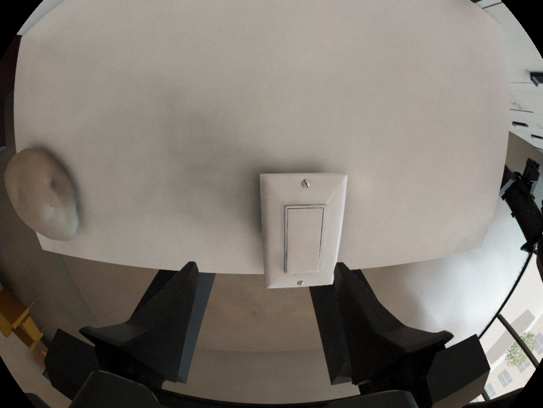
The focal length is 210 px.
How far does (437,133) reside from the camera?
17.7 cm

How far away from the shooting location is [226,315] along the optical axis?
50.63 inches

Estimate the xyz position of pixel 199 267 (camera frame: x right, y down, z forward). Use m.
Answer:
(-0.084, 0.073, 0.229)

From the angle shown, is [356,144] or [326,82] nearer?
[326,82]

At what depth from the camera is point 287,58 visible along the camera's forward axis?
156mm

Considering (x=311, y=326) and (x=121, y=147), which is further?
(x=311, y=326)

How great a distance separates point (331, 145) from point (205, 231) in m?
0.150

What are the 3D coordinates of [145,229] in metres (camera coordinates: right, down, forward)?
(-0.143, 0.028, 0.211)

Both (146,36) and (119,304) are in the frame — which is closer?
(146,36)

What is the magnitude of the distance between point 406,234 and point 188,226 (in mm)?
251

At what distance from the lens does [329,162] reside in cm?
19.0

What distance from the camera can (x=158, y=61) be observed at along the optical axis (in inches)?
5.90

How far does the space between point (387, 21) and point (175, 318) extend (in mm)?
298

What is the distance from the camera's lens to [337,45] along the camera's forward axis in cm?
15.0

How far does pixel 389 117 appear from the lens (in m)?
0.174

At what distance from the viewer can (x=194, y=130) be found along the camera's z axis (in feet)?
0.580

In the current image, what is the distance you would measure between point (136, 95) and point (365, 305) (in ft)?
0.806
